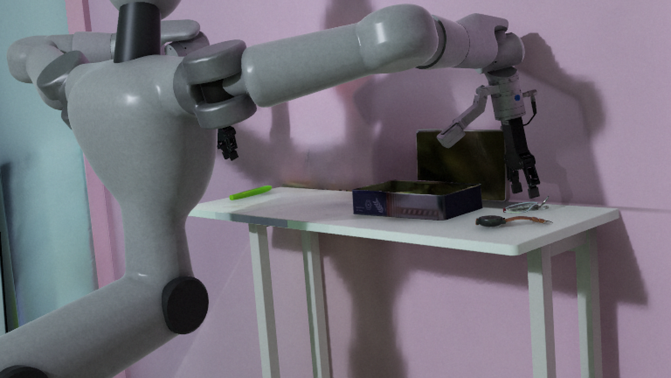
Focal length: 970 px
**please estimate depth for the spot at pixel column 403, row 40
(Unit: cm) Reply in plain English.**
Looking through the camera, the spot at pixel column 403, row 40 is about 145 cm away.

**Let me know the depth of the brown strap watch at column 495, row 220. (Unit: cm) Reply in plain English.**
Looking through the camera, the brown strap watch at column 495, row 220 is about 167 cm away.

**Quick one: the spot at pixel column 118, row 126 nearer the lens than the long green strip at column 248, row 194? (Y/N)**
Y.

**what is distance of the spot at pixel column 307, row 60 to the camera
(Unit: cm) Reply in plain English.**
The spot at pixel column 307, row 60 sits 150 cm from the camera.

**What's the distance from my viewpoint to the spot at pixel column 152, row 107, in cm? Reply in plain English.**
The camera sees the spot at pixel column 152, row 107 at a depth of 159 cm.

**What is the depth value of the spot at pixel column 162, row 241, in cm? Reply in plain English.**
Relative to the camera, the spot at pixel column 162, row 241 sits at a depth of 171 cm.

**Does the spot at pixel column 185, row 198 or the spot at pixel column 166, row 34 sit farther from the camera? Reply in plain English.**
Of the spot at pixel column 185, row 198 and the spot at pixel column 166, row 34, the more remote from the camera is the spot at pixel column 166, row 34.

